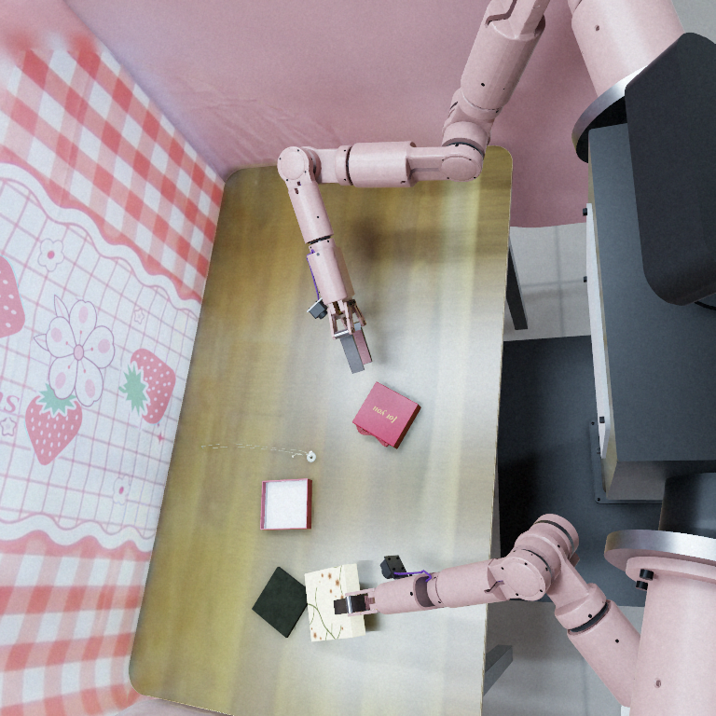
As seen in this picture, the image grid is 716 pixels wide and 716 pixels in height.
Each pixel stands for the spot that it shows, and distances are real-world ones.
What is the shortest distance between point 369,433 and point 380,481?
0.264 feet

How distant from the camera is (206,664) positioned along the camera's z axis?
42.11 inches

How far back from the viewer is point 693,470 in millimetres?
504

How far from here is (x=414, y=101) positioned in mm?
1129

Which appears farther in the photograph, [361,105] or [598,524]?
[598,524]

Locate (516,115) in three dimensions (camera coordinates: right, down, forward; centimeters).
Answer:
(27.5, -42.3, 112.2)

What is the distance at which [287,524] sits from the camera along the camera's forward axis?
1096 millimetres

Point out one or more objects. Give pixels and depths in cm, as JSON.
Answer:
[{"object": "red box lid", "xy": [390, 419], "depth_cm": 107.1}, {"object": "black insert card", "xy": [280, 595], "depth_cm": 105.7}]

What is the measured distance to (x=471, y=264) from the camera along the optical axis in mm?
1138

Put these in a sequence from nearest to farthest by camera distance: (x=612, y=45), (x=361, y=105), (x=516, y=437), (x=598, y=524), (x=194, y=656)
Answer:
(x=612, y=45) → (x=194, y=656) → (x=361, y=105) → (x=598, y=524) → (x=516, y=437)

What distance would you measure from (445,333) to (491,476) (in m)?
0.26

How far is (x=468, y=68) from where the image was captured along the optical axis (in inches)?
32.96

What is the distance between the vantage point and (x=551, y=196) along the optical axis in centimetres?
136.7

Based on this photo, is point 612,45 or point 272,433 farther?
point 272,433

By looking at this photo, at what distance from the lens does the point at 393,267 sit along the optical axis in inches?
46.65

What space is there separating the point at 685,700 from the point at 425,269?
823 mm

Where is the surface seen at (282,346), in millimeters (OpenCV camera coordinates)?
(-141, -22, 1209)

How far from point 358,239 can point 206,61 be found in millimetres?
399
